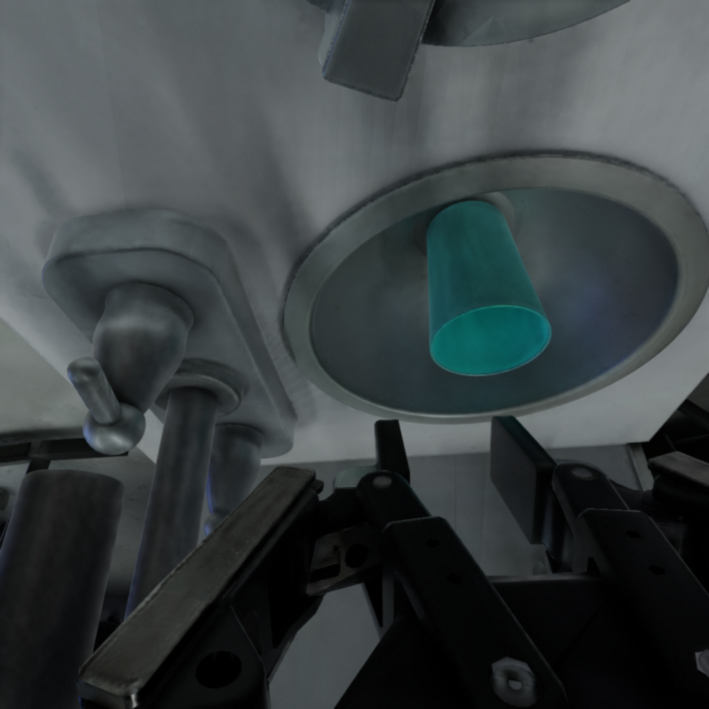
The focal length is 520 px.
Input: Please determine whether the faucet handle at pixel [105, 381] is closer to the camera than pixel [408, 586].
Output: No.
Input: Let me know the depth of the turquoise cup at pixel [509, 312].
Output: 236 millimetres.
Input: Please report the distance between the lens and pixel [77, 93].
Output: 130 millimetres.
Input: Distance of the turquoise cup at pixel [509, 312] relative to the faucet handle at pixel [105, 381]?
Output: 172 millimetres.
